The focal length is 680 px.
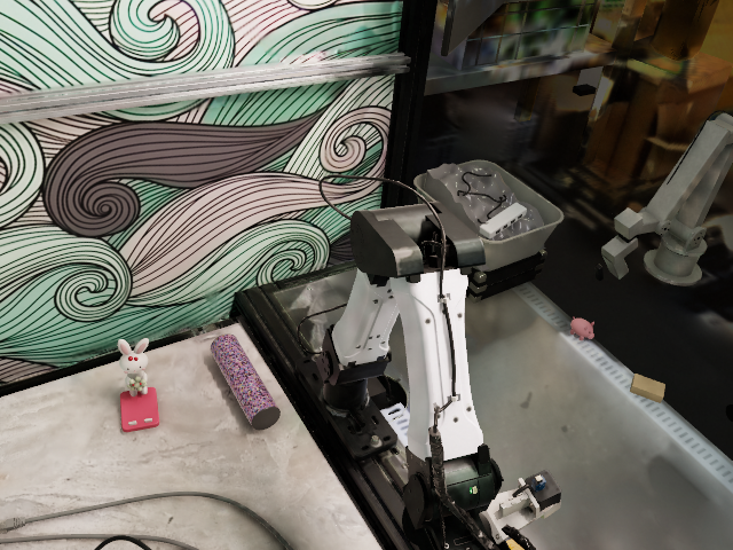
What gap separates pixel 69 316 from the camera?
3.477 feet

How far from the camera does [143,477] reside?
0.90 meters

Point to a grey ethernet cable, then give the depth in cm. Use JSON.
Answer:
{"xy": [20, 521], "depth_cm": 82.7}

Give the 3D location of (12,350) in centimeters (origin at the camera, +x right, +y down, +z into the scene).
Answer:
(-53.8, 11.4, 103.9)

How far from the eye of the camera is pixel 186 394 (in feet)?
3.33

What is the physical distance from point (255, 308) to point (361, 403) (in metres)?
0.30

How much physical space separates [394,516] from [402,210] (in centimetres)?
42.4

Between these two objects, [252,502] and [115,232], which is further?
[115,232]

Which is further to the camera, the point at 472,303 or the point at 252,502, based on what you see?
the point at 472,303

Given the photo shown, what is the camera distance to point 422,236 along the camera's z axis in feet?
2.23

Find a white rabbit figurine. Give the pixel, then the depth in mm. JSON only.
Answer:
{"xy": [146, 410], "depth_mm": 975}

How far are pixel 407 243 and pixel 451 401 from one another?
0.500 feet

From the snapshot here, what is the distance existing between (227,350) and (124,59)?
432 mm

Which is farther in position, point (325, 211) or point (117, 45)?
point (325, 211)

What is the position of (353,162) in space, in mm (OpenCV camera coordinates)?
(-23, -193, 1170)

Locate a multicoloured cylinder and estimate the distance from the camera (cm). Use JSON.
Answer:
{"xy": [223, 354], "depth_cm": 102.9}

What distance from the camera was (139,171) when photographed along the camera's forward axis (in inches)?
38.62

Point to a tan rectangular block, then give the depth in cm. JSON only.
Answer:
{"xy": [655, 391], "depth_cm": 107.9}

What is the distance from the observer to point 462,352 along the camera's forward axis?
64.2 cm

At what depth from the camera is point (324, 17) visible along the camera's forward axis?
3.237ft

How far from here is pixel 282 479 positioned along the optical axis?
91.5 cm
